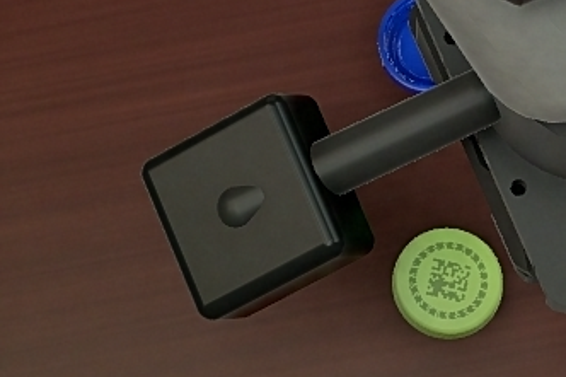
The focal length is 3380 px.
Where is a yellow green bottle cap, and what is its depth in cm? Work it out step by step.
Position in the image: (452, 275)
Edge pixels: (392, 284), (502, 284)
Size in the image = 502 − 392 = 110 px
Actual size ≈ 3.1 cm
Distance from the camera = focal length × actual size ÷ size in the image = 3380 × 3.1 ÷ 110 = 95.3 cm
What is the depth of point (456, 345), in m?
0.946
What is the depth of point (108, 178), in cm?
95.2
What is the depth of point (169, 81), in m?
0.959
